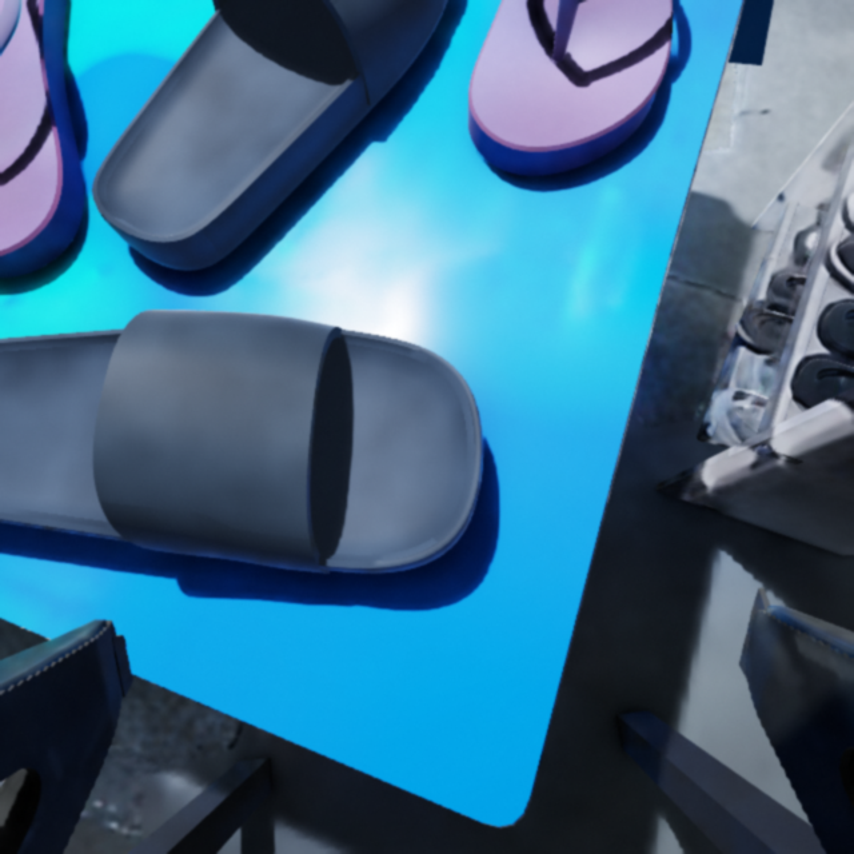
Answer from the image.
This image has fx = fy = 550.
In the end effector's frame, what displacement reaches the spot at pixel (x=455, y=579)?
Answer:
right 1 cm, down 7 cm and forward 12 cm
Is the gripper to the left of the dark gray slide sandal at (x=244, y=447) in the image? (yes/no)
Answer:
no
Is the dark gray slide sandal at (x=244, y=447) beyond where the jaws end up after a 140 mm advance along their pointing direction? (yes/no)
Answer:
no
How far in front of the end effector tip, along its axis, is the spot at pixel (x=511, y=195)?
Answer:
22 cm
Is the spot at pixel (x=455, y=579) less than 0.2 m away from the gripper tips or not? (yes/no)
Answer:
yes
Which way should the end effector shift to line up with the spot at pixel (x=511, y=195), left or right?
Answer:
right
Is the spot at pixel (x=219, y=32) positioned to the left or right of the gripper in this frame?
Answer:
left
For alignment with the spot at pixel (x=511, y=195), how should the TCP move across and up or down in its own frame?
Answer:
right 4 cm and up 8 cm
